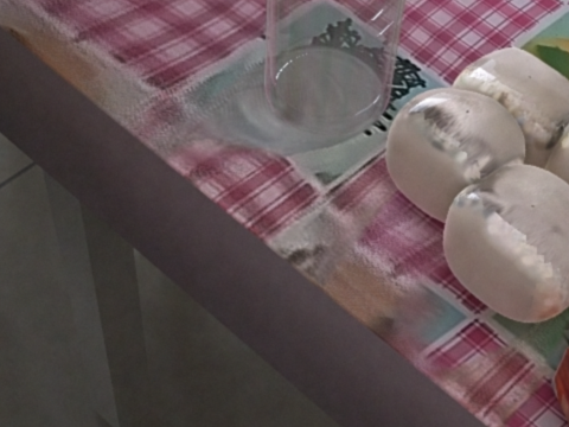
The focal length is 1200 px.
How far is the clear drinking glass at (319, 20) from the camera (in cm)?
71.5
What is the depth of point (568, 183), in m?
0.705
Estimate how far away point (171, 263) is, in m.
0.837
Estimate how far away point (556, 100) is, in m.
0.714
